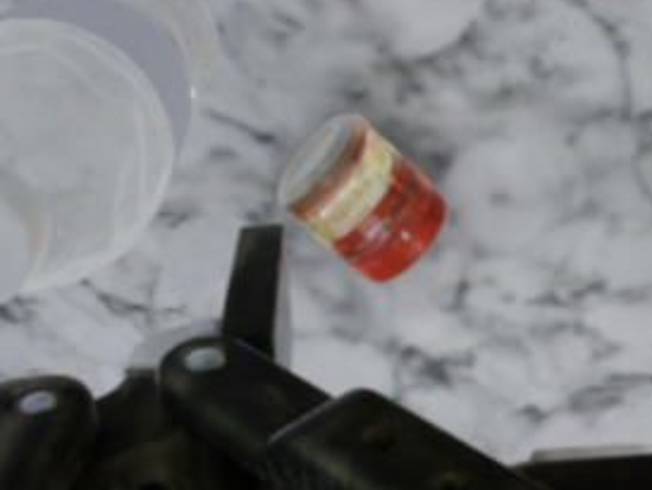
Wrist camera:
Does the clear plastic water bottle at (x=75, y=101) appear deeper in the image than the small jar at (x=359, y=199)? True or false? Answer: false
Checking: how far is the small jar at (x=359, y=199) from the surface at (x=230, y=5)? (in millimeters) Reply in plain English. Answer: The small jar at (x=359, y=199) and the surface at (x=230, y=5) are 89 mm apart.
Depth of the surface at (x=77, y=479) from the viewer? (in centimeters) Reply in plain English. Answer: The camera is separated from the surface at (x=77, y=479) by 10.5 cm.
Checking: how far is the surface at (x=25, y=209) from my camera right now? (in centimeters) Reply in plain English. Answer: The surface at (x=25, y=209) sits 17.9 cm from the camera.
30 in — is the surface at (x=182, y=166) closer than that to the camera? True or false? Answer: true
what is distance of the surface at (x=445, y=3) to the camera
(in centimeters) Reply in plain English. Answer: From the viewpoint of this photo, the surface at (x=445, y=3) is 35.5 cm away.
